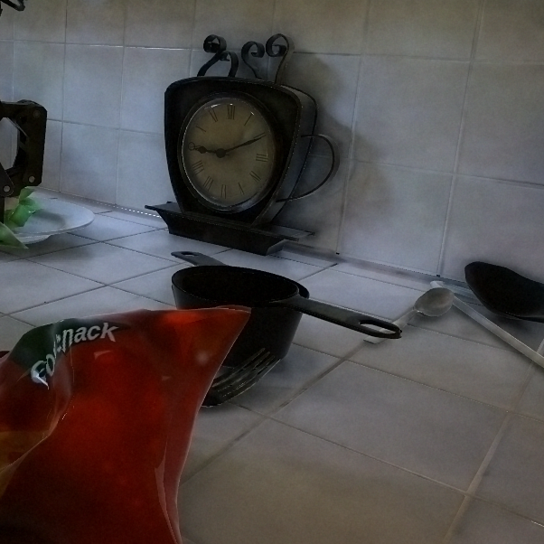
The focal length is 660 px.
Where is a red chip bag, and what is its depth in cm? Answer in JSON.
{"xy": [116, 472], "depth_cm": 22.7}
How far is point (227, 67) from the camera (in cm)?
79.3
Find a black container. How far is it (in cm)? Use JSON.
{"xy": [221, 282], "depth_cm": 49.5}
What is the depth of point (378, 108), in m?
0.69
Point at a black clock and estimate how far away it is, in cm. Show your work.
Location: (245, 134)
Edges: (231, 248), (267, 39)
Size in the image = sqrt((267 - 231)^2 + (248 - 39)^2) = 212 px
Real size ≈ 23.5 cm
Distance from the camera = focal length * real size / size in the image = 660 * 23.5 / 212 = 73.2 cm
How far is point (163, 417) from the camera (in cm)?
25.1
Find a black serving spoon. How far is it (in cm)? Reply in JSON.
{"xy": [504, 286], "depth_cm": 62.1}
